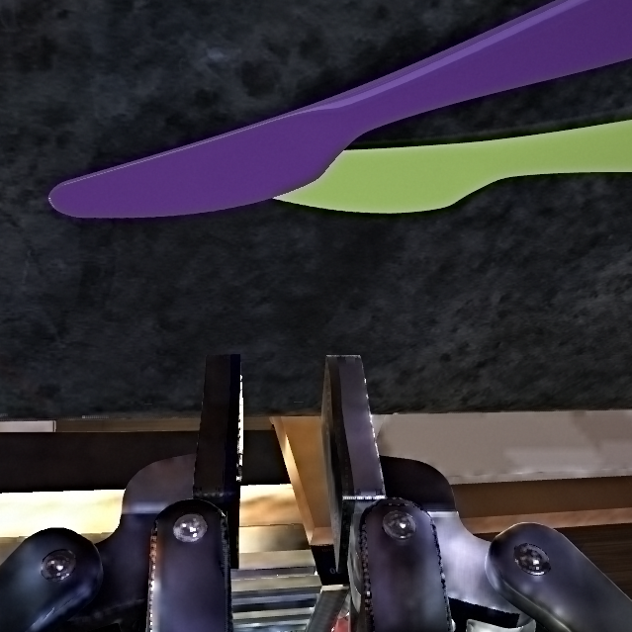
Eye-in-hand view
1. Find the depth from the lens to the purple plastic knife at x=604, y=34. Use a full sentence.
The camera sees the purple plastic knife at x=604, y=34 at a depth of 19.6 cm.
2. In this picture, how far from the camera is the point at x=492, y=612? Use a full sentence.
The z-distance from the camera to the point at x=492, y=612 is 11.0 cm.
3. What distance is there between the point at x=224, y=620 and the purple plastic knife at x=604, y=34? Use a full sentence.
The segment joining the point at x=224, y=620 and the purple plastic knife at x=604, y=34 has a length of 17.3 cm.
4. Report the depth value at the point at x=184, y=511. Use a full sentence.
Measured from the camera, the point at x=184, y=511 is 11.3 cm away.
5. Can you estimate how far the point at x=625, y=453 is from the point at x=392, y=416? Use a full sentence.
The direct distance between the point at x=392, y=416 and the point at x=625, y=453 works out to 16.8 cm.
